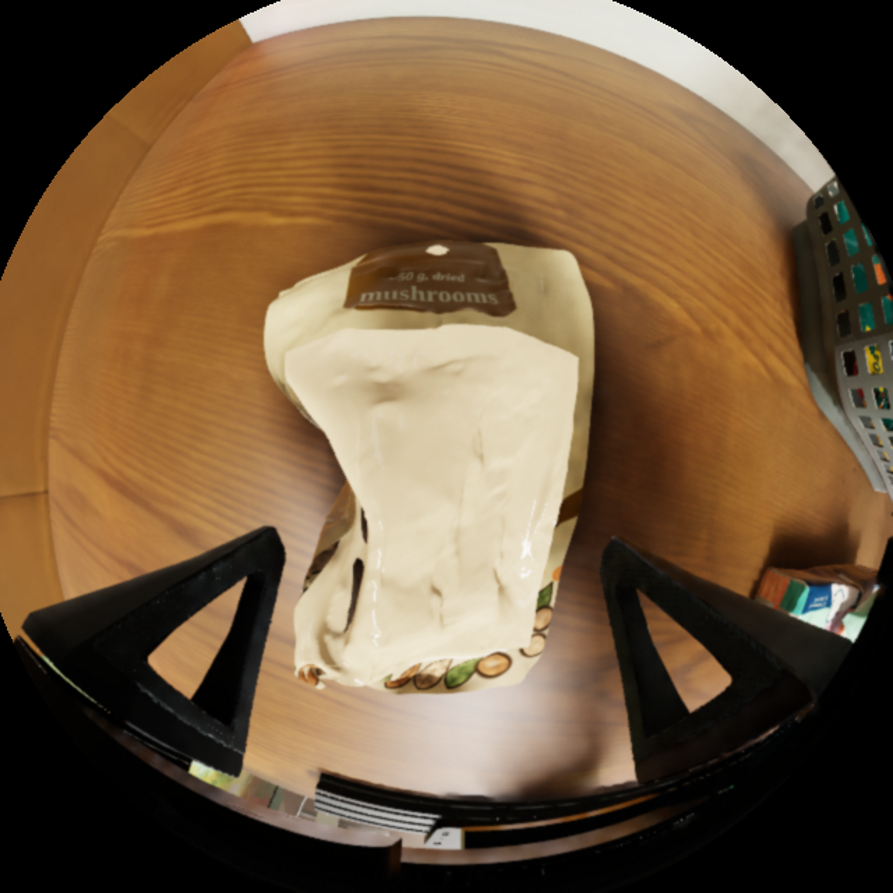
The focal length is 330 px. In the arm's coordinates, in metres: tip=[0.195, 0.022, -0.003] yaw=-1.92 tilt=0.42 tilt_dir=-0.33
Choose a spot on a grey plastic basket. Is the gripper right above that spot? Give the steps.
Grey plastic basket: at (811, 376)
Going straight down, the gripper lands at: (445, 548)
Error right in the picture ≈ 0.280 m
Error up in the picture ≈ 0.098 m
Picture right, in the arm's axes = (cos(yaw), sin(yaw)) = (cos(-1.92), sin(-1.92)) = (-0.342, -0.940)
Picture up, in the arm's axes = (-sin(yaw), cos(yaw)) = (0.940, -0.342)
Move = error right × picture right + error up × picture up = 0.280 × (-0.342, -0.940) + 0.098 × (0.940, -0.342) = (-0.004, -0.297) m
Goal = tip + move = (0.195, 0.022) + (-0.004, -0.297) = (0.191, -0.275) m
Distance to move = √((-0.004)² + (-0.297)²) = 0.297 m
Lined up (within 0.02 m)? 0.297 ≥ 0.02, so no
